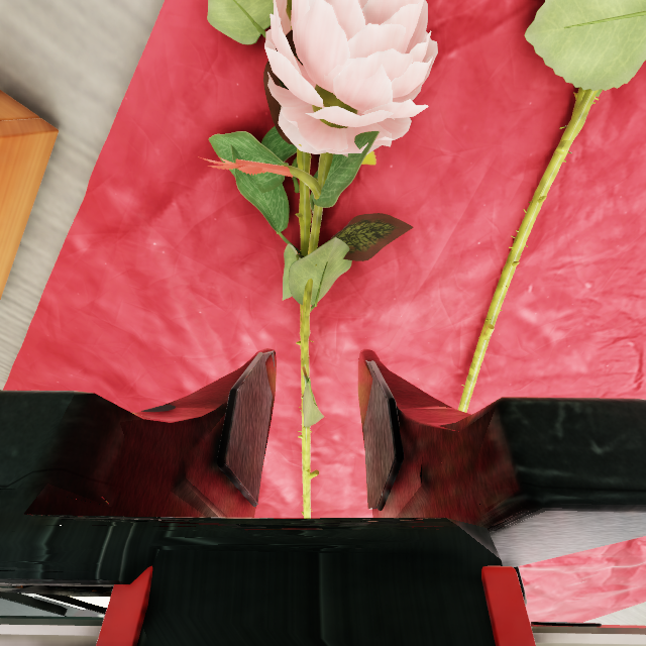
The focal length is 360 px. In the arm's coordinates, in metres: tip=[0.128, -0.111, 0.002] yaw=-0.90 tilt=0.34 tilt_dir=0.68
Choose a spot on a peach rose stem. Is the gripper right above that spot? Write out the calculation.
Peach rose stem: at (580, 27)
Going straight down, the gripper lands at: (317, 305)
Error right in the picture ≈ 0.078 m
Error up in the picture ≈ 0.099 m
Picture right, in the arm's axes = (cos(yaw), sin(yaw)) = (cos(-0.90), sin(-0.90)) = (0.622, -0.783)
Picture up, in the arm's axes = (-sin(yaw), cos(yaw)) = (0.783, 0.622)
Move = error right · picture right + error up · picture up = 0.078 · (0.622, -0.783) + 0.099 · (0.783, 0.622) = (0.126, 0.001) m
Goal = tip + move = (0.128, -0.111) + (0.126, 0.001) = (0.254, -0.110) m
Length of the move = √(0.126² + 0.001²) = 0.126 m
Lined up (within 0.02 m)? 0.126 ≥ 0.02, so no
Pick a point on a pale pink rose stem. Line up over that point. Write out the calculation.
Pale pink rose stem: at (328, 50)
Going straight down, the gripper lands at: (317, 305)
Error right in the picture ≈ 0.005 m
Error up in the picture ≈ 0.092 m
Picture right, in the arm's axes = (cos(yaw), sin(yaw)) = (cos(-0.90), sin(-0.90)) = (0.622, -0.783)
Picture up, in the arm's axes = (-sin(yaw), cos(yaw)) = (0.783, 0.622)
Move = error right · picture right + error up · picture up = 0.005 · (0.622, -0.783) + 0.092 · (0.783, 0.622) = (0.075, 0.053) m
Goal = tip + move = (0.128, -0.111) + (0.075, 0.053) = (0.203, -0.058) m
Length of the move = √(0.075² + 0.053²) = 0.092 m
Lined up already (within 0.02 m)? 0.092 ≥ 0.02, so no
